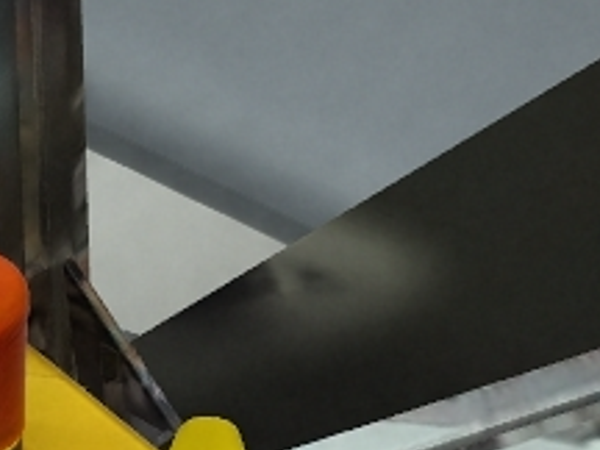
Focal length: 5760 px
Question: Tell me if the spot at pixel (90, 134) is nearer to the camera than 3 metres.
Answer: Yes

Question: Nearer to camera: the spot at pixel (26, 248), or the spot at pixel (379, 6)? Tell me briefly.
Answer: The spot at pixel (26, 248), I think.

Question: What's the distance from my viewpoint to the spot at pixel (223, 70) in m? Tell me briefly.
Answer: Estimated at 2.0 metres.

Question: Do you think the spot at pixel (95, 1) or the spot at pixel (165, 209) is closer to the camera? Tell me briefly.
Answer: The nearer one is the spot at pixel (95, 1).

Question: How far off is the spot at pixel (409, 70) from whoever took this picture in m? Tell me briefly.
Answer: Roughly 2.0 metres.

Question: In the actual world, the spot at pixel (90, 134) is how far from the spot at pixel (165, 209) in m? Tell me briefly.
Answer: 0.8 metres

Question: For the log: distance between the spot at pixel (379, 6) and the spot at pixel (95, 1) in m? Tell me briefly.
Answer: That's roughly 0.1 metres.

